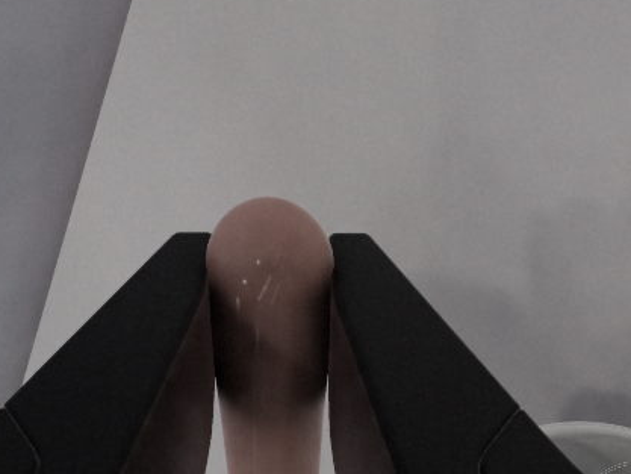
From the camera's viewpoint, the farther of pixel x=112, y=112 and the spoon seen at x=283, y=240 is pixel x=112, y=112.
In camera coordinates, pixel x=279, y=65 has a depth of 30 cm.
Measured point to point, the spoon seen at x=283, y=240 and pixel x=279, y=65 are 22 cm apart.
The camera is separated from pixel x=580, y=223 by 24 cm.
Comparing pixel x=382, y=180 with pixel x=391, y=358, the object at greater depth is pixel x=382, y=180.
